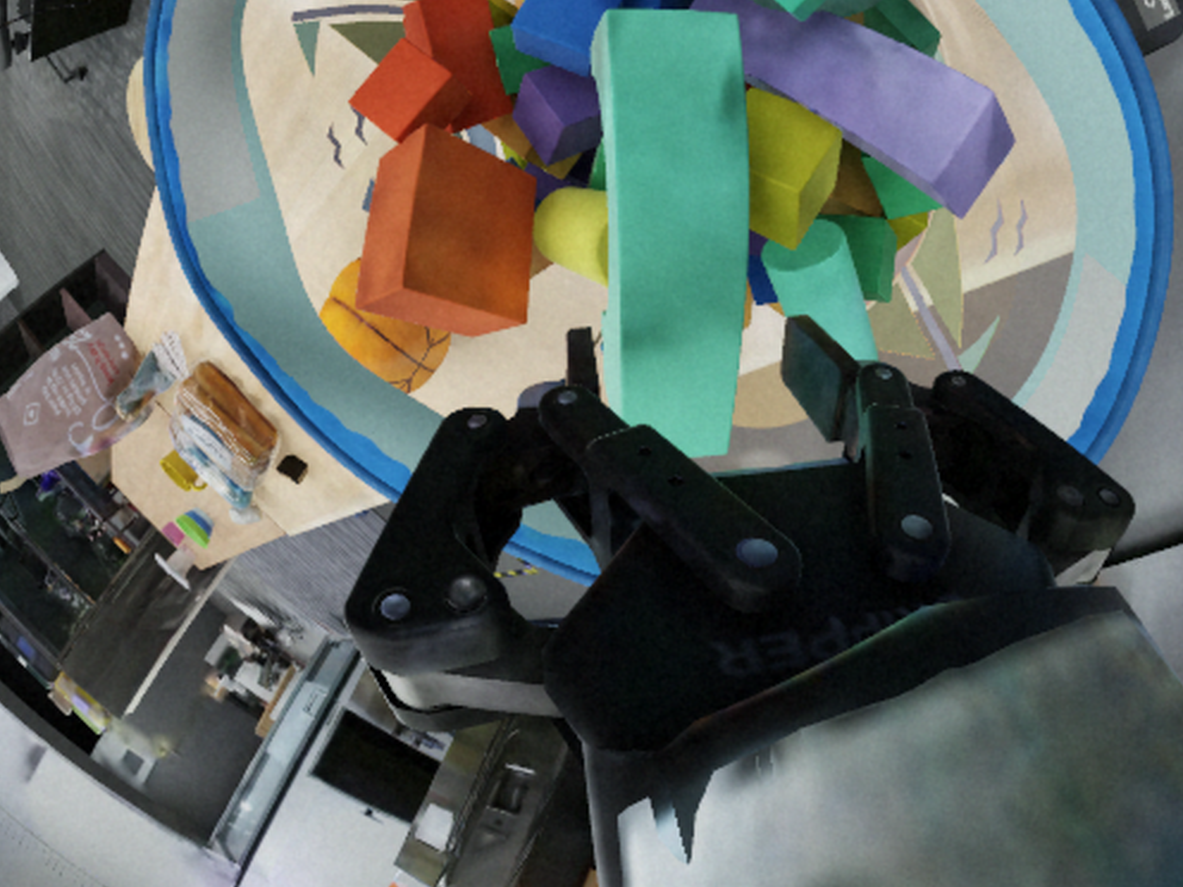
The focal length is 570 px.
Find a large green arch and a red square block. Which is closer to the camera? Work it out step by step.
Large green arch: at (645, 84), depth ≈ 13.8 cm
Red square block: at (449, 253), depth ≈ 21.5 cm
Depths: 13.8 < 21.5
Closer: large green arch
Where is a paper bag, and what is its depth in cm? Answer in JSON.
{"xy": [48, 397], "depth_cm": 73.3}
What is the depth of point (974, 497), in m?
0.114
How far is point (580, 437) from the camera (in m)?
0.105
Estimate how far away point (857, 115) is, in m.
0.145
